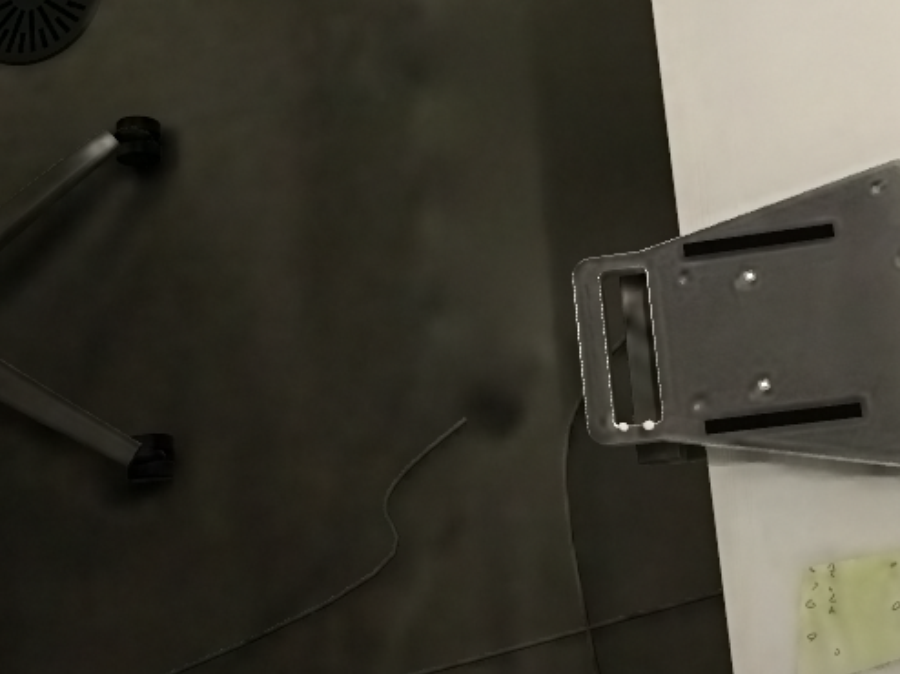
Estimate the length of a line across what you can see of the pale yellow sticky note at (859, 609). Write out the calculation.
Physical size ≈ 6.3 cm
Edge pixels: (851, 559), (869, 668)
Apparent size = √((869 − 851)² + (668 − 559)²) = 110 px
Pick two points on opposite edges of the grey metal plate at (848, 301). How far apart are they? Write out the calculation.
Physical size ≈ 16.6 cm
Edge pixels: (803, 456), (806, 191)
Apparent size = √((806 − 803)² + (456 − 191)²) = 265 px
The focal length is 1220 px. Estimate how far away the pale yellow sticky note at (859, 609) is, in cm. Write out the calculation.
Depth = focal length × physical size / apparent size = 1220 × 6.3 / 110 = 69.9 cm
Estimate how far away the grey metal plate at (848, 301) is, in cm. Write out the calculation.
Depth = focal length × physical size / apparent size = 1220 × 16.6 / 265 = 76.4 cm
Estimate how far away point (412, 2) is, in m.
1.585
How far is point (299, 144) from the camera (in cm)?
156.6
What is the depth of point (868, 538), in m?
0.737
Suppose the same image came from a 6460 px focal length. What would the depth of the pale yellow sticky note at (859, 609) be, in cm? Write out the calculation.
Depth = focal length × physical size / apparent size = 6460 × 6.3 / 110 = 370.0 cm
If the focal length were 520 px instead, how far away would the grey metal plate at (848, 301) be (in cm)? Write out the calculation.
Depth = focal length × physical size / apparent size = 520 × 16.6 / 265 = 32.6 cm
